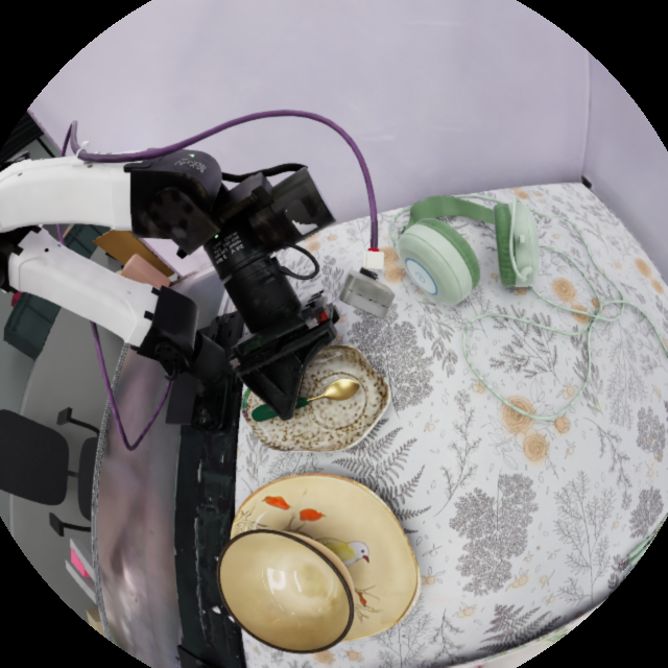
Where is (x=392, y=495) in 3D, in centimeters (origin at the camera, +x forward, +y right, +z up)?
(22.0, 5.8, -15.9)

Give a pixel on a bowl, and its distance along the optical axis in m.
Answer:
(294, 604), 0.158 m

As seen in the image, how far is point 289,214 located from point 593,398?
35.3 cm

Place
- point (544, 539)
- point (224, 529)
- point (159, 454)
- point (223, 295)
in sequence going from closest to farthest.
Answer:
point (544, 539) < point (224, 529) < point (159, 454) < point (223, 295)

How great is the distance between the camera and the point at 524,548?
0.140 m

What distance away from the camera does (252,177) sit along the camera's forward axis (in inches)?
7.51

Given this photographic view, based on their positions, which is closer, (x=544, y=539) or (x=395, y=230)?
(x=544, y=539)

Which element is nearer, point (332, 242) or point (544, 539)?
point (544, 539)

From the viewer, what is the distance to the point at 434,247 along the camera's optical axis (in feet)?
0.748

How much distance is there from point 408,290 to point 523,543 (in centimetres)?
32.6

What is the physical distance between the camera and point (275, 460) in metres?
0.281

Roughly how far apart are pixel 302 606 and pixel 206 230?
1.148 feet

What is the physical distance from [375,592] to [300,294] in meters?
0.398

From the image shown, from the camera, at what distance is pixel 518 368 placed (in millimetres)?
231

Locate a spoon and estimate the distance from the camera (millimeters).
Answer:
(343,387), 279 millimeters

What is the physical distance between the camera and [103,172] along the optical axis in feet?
0.359

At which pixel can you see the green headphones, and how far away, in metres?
(440, 279), 0.240 metres

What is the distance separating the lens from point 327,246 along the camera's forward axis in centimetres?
43.7

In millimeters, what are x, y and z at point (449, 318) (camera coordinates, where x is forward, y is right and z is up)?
(291, 137, 18)

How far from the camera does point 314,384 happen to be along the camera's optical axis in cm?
30.4
